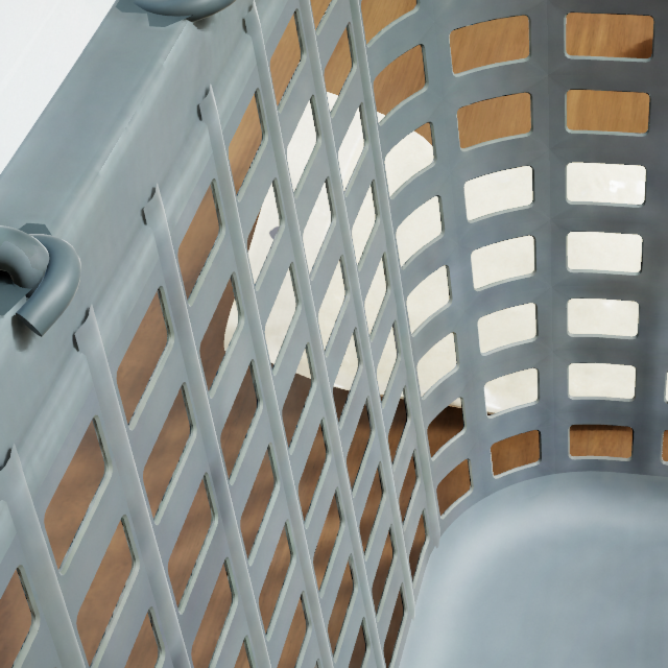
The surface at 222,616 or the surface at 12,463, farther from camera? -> the surface at 222,616
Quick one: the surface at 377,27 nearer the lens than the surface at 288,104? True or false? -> false
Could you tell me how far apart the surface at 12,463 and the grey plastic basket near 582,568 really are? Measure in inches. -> 12.7 inches
